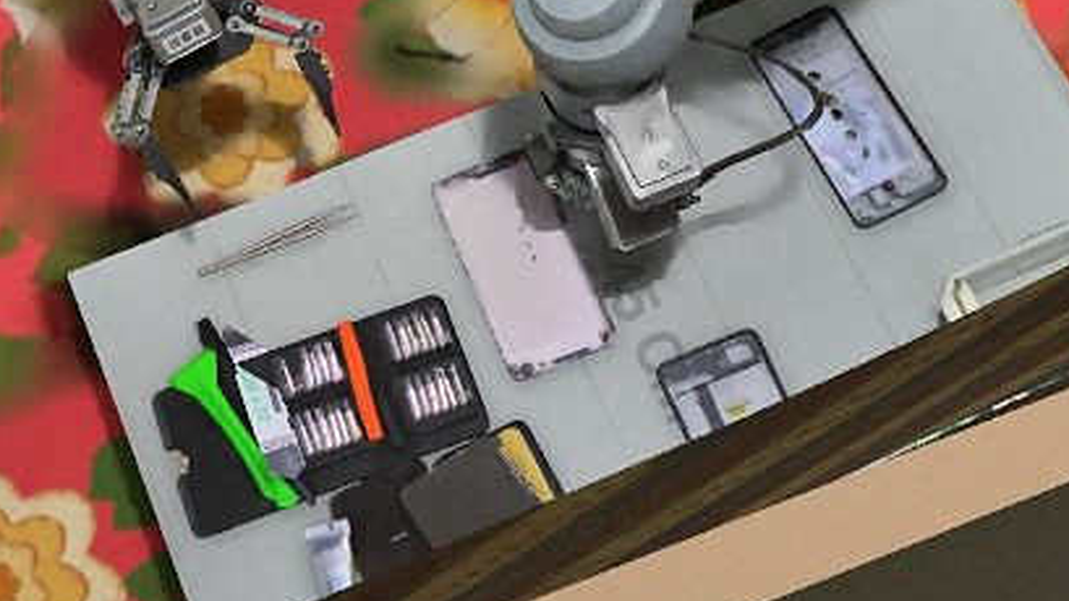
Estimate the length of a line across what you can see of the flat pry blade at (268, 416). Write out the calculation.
Real size ≈ 7.3 cm
Endpoints: (255, 376), (289, 477)
Apparent size = √((289 − 255)² + (477 − 376)²) = 107 px
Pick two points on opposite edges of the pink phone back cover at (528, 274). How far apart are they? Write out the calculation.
Real size ≈ 15.2 cm
Endpoints: (481, 164), (567, 363)
Apparent size = √((567 − 481)² + (363 − 164)²) = 217 px
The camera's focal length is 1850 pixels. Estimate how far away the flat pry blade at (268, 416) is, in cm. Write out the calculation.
Distance from the camera = focal length × real size ÷ apparent size = 1850 × 7.3 ÷ 107 = 126.2 cm
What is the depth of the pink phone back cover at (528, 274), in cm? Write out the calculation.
Distance from the camera = focal length × real size ÷ apparent size = 1850 × 15.2 ÷ 217 = 129.6 cm
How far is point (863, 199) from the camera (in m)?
1.26
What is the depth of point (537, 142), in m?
1.14
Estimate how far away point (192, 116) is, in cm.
148.4
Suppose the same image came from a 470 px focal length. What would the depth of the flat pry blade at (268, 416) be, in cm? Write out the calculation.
Distance from the camera = focal length × real size ÷ apparent size = 470 × 7.3 ÷ 107 = 32.1 cm
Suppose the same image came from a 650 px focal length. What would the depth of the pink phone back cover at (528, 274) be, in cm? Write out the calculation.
Distance from the camera = focal length × real size ÷ apparent size = 650 × 15.2 ÷ 217 = 45.5 cm
